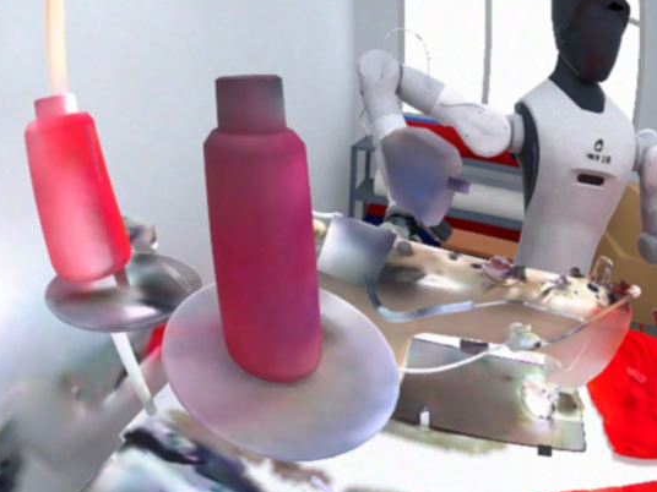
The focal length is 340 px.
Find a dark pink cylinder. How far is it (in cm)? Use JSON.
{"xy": [242, 241], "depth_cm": 10.8}
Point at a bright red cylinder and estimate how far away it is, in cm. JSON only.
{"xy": [71, 242], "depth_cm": 16.5}
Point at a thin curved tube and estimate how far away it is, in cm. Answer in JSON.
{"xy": [389, 315], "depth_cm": 35.3}
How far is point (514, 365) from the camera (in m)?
0.481
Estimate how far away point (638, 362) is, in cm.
39.3
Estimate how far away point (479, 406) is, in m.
0.423
